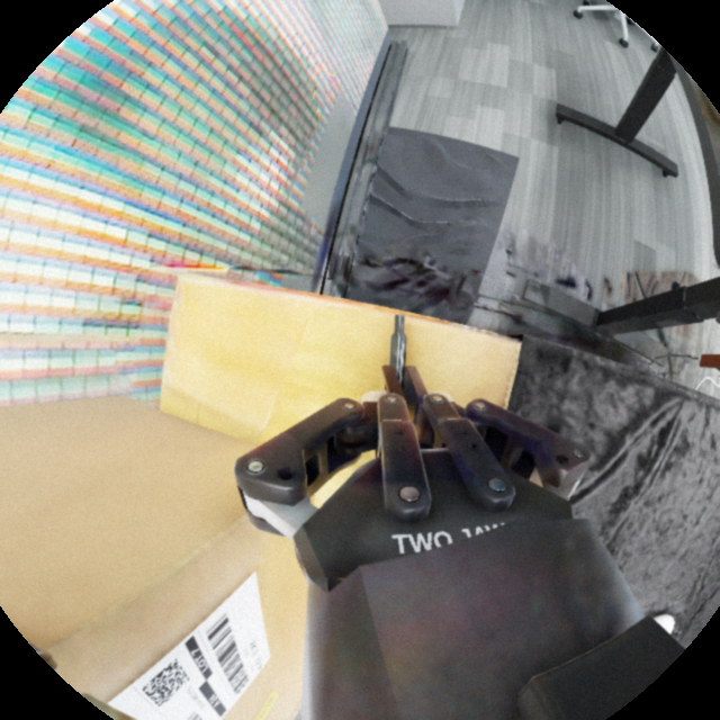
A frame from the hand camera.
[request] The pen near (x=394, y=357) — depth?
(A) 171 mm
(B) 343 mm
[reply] (A) 171 mm
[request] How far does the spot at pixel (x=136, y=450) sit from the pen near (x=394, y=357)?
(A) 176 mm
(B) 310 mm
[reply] (A) 176 mm
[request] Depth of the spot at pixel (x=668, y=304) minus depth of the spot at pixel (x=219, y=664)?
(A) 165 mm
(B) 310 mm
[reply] (B) 310 mm
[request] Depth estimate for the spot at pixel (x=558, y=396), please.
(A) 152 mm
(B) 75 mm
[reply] (A) 152 mm
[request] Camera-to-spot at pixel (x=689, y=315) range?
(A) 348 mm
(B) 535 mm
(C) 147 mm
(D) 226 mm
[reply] (A) 348 mm
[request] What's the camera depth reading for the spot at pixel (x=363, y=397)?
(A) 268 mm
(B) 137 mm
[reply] (B) 137 mm
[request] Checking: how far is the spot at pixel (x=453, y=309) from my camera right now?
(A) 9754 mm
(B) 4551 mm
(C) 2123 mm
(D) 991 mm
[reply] (D) 991 mm
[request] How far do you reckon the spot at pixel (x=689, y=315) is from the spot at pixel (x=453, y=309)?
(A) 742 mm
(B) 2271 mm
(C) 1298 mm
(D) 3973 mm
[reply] (A) 742 mm
